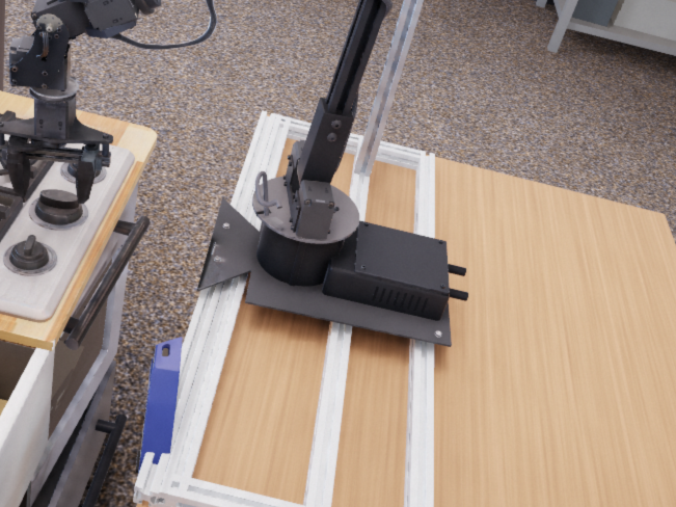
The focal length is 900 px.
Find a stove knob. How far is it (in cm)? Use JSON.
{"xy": [58, 209], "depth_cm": 91.0}
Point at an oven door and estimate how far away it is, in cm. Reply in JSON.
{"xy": [97, 433], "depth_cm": 124.9}
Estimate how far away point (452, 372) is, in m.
0.88
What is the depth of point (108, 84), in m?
2.22
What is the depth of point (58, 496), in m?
1.07
